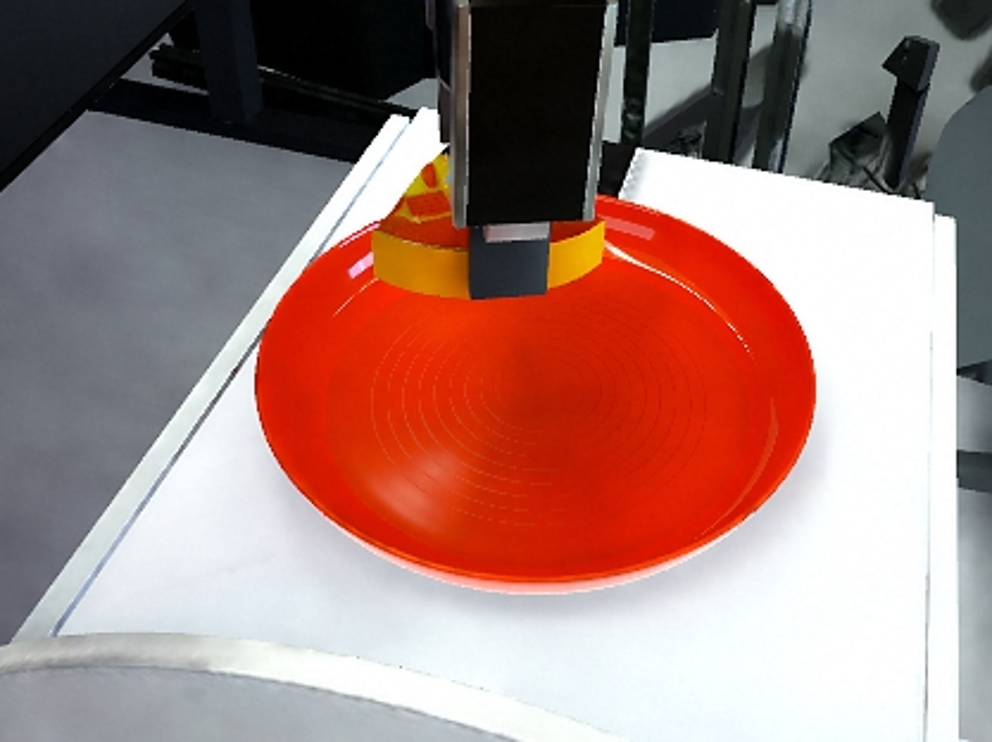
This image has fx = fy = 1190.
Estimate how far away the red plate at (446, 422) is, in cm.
39.1
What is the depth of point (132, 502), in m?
0.358
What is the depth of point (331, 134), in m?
1.924
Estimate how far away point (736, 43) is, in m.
1.654
